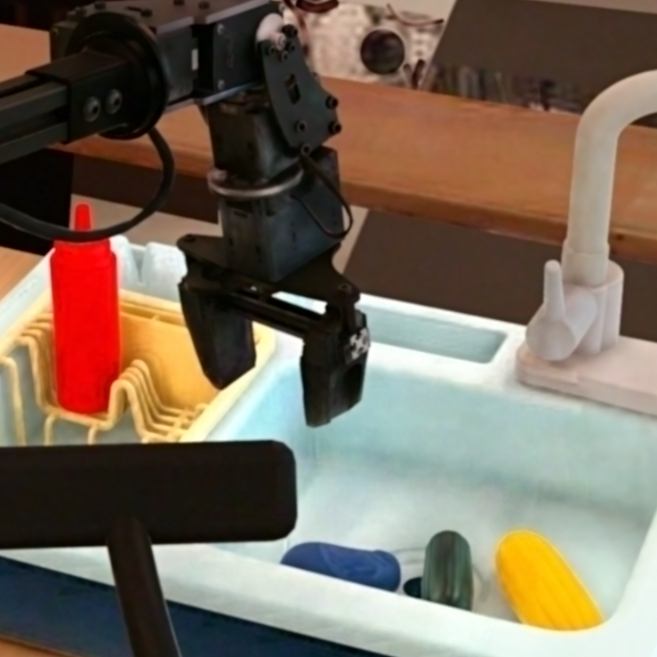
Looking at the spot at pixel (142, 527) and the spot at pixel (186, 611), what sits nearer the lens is the spot at pixel (142, 527).
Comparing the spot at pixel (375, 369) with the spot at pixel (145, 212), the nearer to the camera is the spot at pixel (145, 212).
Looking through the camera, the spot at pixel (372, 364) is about 1.14 m away.
